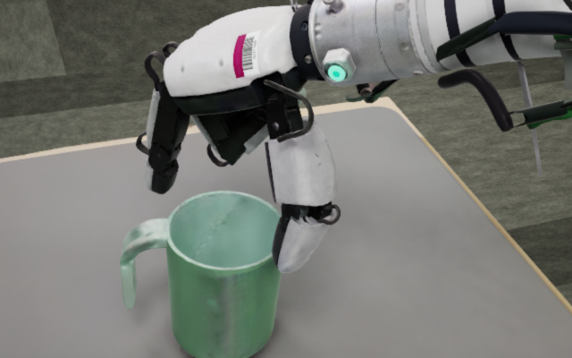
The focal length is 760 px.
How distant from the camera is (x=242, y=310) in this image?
1.735 ft

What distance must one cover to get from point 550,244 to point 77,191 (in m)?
1.486

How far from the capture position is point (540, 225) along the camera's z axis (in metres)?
1.973

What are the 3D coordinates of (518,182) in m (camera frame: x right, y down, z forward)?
(0.652, 0.009, 2.122)

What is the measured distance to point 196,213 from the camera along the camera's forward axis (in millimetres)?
567

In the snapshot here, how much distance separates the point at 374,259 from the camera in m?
0.671

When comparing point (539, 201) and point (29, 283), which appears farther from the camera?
point (539, 201)

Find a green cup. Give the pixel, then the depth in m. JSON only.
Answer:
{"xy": [240, 270], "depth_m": 0.503}

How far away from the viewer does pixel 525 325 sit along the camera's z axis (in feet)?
2.039

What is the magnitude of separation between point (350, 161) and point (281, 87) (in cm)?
36.3

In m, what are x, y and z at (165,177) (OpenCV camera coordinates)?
(-0.086, -0.001, 0.540)

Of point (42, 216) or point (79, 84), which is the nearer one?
point (42, 216)

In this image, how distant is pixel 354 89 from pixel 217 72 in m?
2.044

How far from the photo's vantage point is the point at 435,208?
73.7 cm

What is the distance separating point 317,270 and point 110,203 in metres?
0.206

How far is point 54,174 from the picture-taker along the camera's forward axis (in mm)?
737

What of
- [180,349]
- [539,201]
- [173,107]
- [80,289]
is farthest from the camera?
[539,201]

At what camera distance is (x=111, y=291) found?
61.9cm
